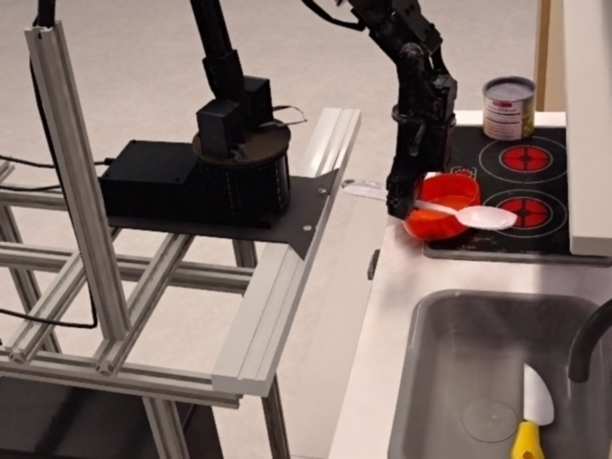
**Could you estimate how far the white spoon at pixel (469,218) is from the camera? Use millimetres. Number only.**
819

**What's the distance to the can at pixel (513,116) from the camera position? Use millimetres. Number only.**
1038

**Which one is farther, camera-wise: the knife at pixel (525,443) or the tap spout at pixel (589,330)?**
knife

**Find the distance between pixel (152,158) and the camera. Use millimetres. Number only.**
938

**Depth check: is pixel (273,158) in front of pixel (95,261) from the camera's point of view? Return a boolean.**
False

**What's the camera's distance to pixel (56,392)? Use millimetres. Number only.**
986

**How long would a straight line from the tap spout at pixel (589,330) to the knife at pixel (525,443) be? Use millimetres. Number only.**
167

